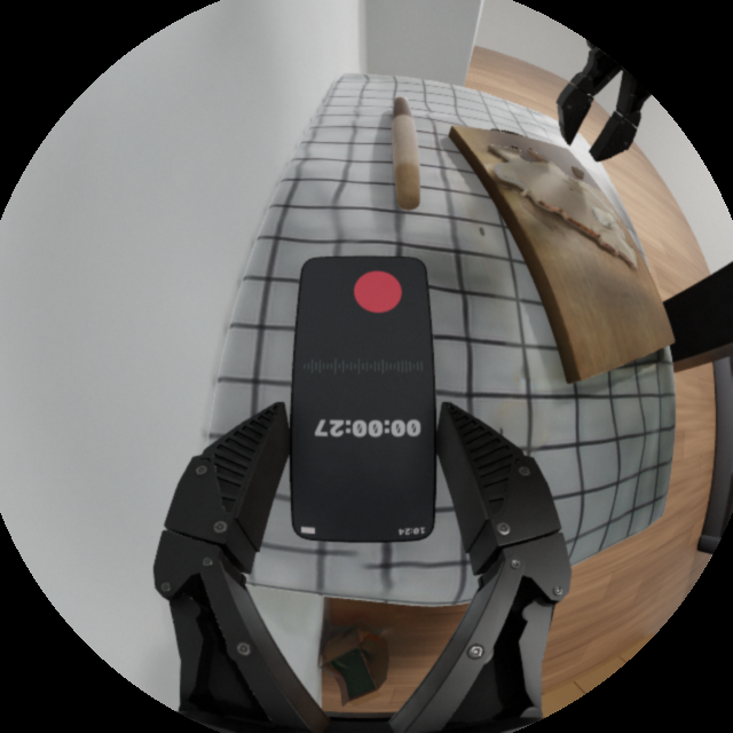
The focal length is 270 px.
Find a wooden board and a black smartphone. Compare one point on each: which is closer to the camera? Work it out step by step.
Wooden board: at (598, 284), depth ~ 17.1 cm
Black smartphone: at (335, 469), depth ~ 12.7 cm
Compare the depths: 12.7 < 17.1
Closer to the camera: black smartphone
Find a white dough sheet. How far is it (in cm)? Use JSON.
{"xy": [574, 194], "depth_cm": 18.8}
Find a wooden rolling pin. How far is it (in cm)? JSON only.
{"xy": [404, 183], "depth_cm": 18.1}
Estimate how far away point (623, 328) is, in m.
0.163
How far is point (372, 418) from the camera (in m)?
0.132
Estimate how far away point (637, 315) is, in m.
0.166
